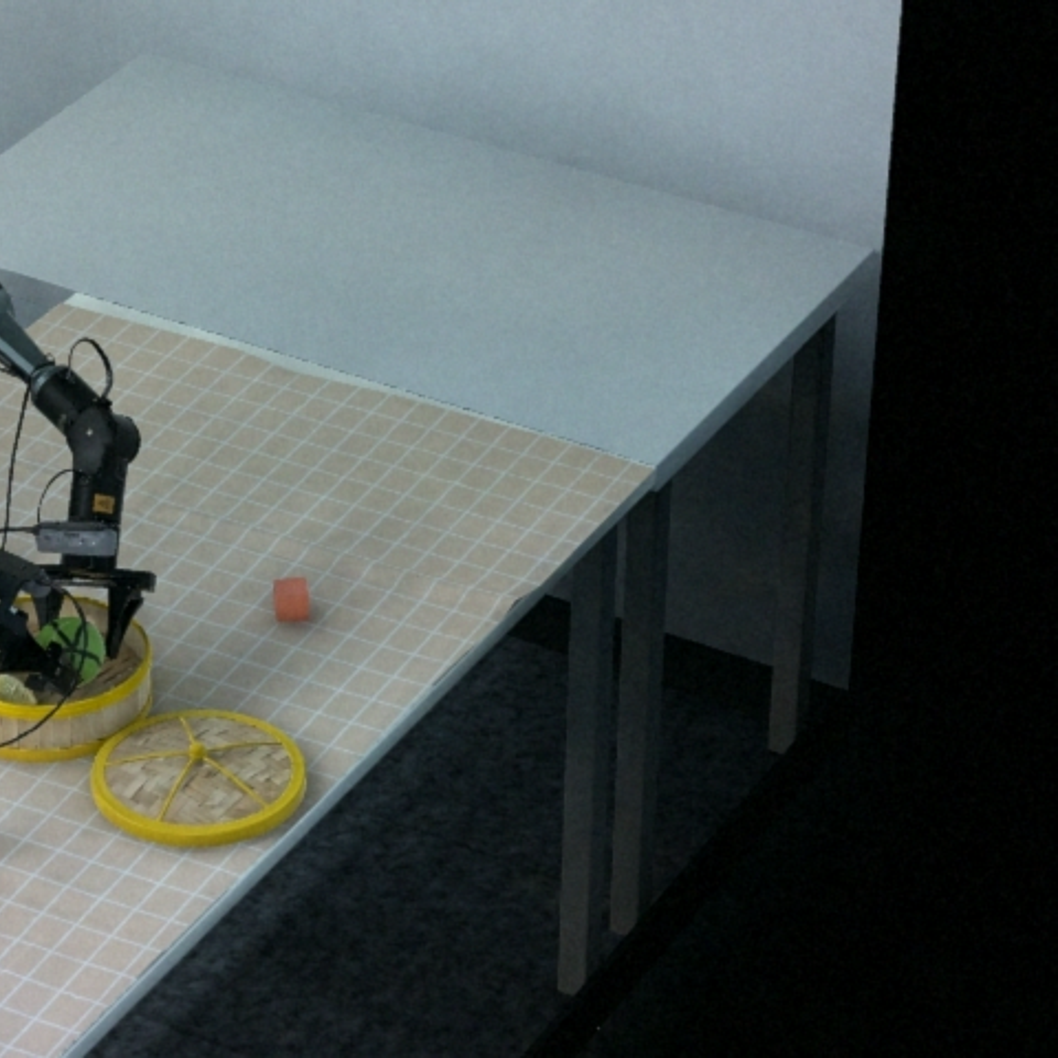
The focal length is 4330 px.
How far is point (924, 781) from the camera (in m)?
5.72
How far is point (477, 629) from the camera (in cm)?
467.3
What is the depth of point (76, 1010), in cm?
412.8
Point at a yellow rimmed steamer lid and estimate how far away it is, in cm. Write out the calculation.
Location: (170, 803)
Edge pixels: (90, 778), (306, 778)
Apparent size = 306 - 90 = 216 px
True size ~ 22.0 cm
Distance = focal length * true size / apparent size = 4330 * 22.0 / 216 = 441.0 cm
